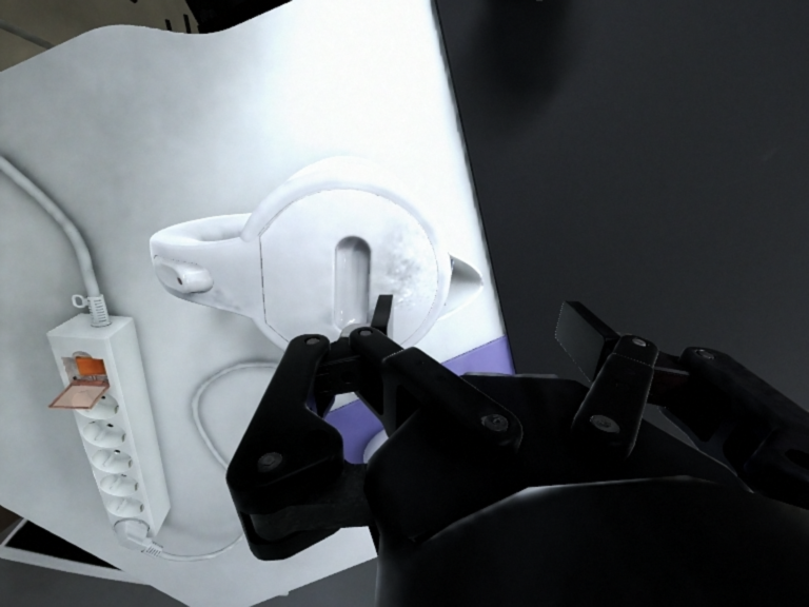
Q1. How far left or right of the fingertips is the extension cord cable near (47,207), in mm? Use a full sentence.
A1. Relative to the jaws, the side-to-side position of the extension cord cable near (47,207) is 346mm to the left.

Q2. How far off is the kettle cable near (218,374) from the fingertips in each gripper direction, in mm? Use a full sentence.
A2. Seen from the gripper's frame, the fingertips reach the kettle cable near (218,374) by moving 260mm to the left, 156mm down and 130mm forward.

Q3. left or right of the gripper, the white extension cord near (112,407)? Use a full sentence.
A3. Compared with the jaws, the white extension cord near (112,407) is off to the left.

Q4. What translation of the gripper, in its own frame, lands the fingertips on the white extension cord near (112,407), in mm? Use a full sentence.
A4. The fingertips will meet the white extension cord near (112,407) after a gripper-frame move of 362mm to the left, 174mm down and 93mm forward.

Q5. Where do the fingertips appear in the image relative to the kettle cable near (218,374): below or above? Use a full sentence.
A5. The fingertips appear above the kettle cable near (218,374) in the image.

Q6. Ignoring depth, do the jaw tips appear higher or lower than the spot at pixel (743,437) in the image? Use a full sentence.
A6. The jaw tips are higher in the image.

